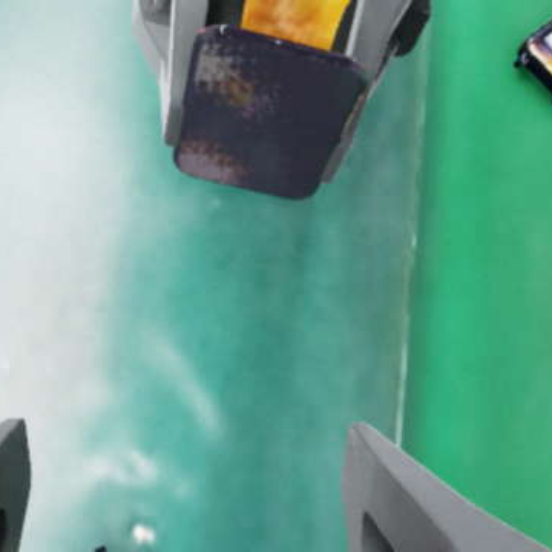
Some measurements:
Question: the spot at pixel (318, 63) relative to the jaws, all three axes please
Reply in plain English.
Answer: Relative to the jaws and in their own frame, the spot at pixel (318, 63) is 25 mm to the right, 58 mm up and 40 mm forward.

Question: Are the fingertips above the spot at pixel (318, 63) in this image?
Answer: No.

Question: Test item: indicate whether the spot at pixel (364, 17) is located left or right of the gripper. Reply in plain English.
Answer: With the gripper as reference, the spot at pixel (364, 17) sits to the right.

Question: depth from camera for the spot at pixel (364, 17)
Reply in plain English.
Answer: The z-distance from the camera to the spot at pixel (364, 17) is 148 mm.

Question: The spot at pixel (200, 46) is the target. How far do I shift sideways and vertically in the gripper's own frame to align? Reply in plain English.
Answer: To center the spot at pixel (200, 46) on the tool axis, the gripper moves 3 mm to the right and 60 mm up.

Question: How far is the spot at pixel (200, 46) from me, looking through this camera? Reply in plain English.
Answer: Seen from the camera, the spot at pixel (200, 46) lies at a depth of 126 mm.

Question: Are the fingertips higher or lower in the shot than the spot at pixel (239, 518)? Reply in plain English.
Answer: In the shot, the fingertips appear higher than the spot at pixel (239, 518).

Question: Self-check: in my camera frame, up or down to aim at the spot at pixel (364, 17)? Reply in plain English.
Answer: Aiming the end effector at the spot at pixel (364, 17) requires, in the camera image, a move up.

